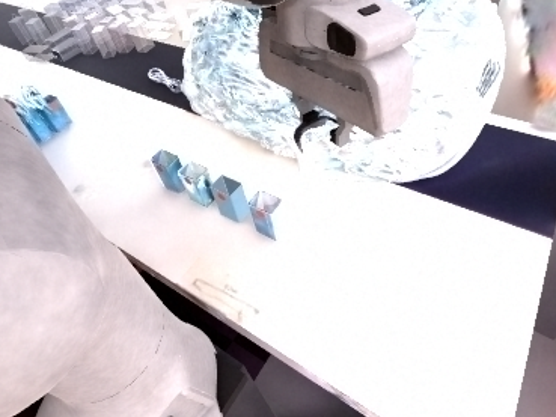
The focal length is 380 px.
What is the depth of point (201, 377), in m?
0.400
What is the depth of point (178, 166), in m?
0.641
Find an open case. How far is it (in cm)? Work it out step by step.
Pixel: (262, 216)
Edges: (261, 191), (276, 240)
Apparent size = √((276 − 261)² + (240 − 191)²) = 51 px
Real size ≈ 7.8 cm
Depth = focal length × real size ÷ apparent size = 380 × 7.8 ÷ 51 = 58.1 cm
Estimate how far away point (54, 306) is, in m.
0.143
